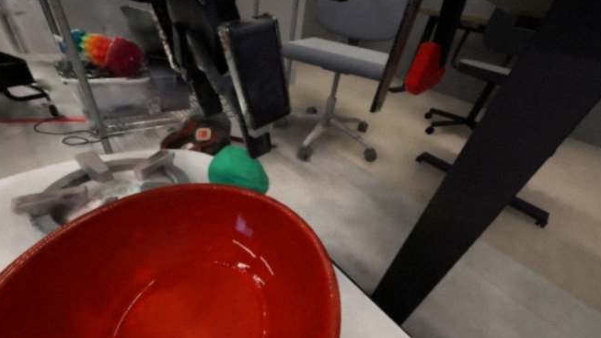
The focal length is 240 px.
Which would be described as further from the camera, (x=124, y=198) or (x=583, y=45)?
(x=583, y=45)

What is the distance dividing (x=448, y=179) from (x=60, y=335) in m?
0.404

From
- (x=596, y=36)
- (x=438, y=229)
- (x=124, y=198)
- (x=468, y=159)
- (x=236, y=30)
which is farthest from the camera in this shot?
(x=438, y=229)

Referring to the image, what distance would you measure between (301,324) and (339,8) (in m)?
1.522

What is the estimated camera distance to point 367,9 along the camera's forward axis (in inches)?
50.41

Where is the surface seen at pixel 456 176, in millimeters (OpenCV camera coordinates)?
(217, 11, 332)

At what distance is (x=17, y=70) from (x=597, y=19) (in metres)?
1.667

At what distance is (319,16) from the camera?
1.364 m

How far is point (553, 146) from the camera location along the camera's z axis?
0.254 m

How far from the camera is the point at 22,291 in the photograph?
0.114 m

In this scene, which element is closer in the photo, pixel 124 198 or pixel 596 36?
pixel 124 198

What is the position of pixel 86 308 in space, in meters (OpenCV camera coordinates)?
(-0.120, 0.078, 0.135)

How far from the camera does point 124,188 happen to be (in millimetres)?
253

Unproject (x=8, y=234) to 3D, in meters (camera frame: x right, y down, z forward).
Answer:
(-0.246, 0.056, 0.208)

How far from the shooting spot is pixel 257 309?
16.0 cm

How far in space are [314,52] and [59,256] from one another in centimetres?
108.8

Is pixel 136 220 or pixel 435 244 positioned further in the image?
pixel 435 244

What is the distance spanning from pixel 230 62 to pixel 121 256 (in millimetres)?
140

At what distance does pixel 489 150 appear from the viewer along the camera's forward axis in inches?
11.68

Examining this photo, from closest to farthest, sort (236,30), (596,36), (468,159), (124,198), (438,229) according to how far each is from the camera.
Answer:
(236,30), (124,198), (596,36), (468,159), (438,229)

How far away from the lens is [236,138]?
1276mm

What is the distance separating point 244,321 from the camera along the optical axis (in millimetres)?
153

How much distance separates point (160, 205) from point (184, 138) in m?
0.950
